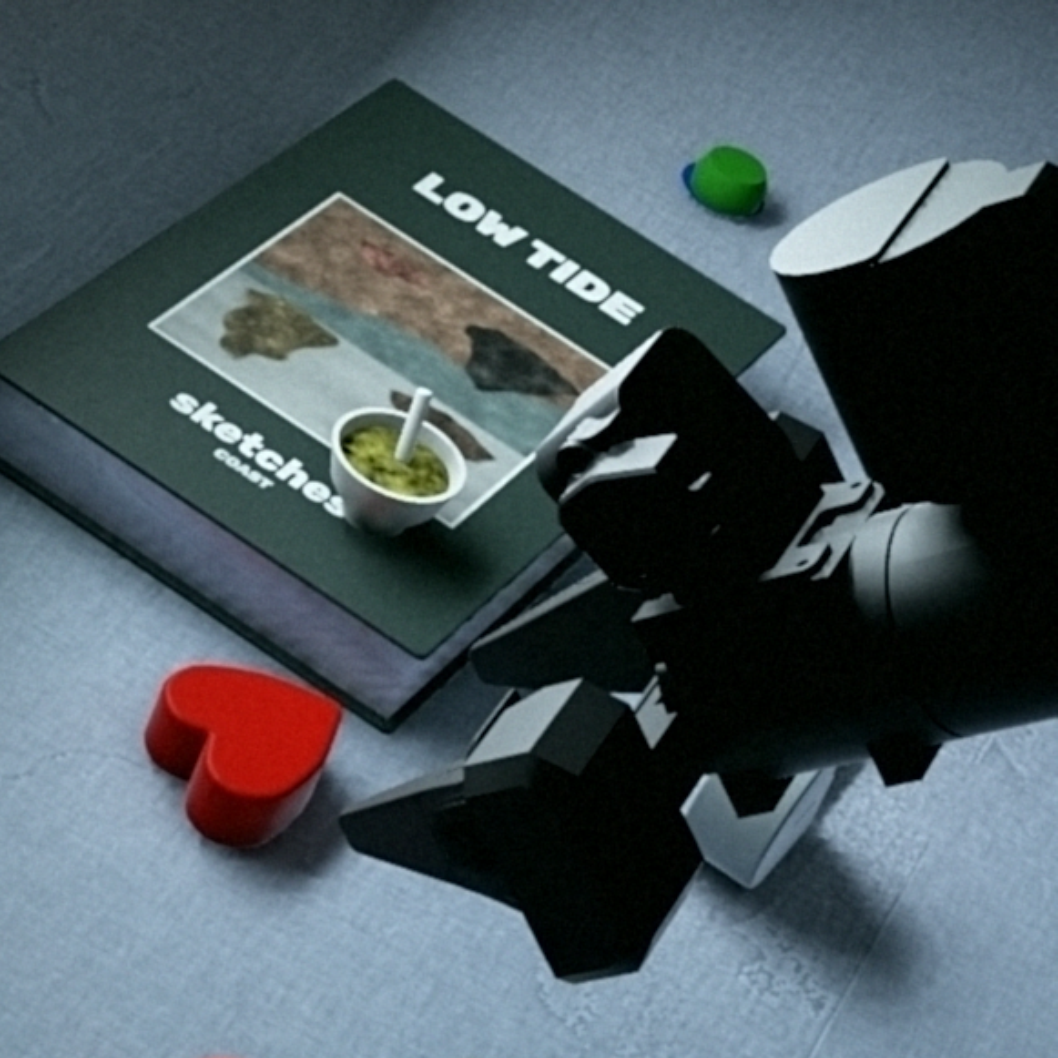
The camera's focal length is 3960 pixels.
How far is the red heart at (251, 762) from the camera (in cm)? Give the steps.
True span ≈ 5.0 cm
Edges: (147, 720), (314, 787)
Span in pixels = √((314 - 147)² + (787 - 720)²) = 180 px
Depth = focal length × true span / span in pixels = 3960 × 5.0 / 180 = 110.0 cm
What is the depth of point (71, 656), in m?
1.130
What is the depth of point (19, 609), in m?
1.137
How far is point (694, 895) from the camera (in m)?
1.142
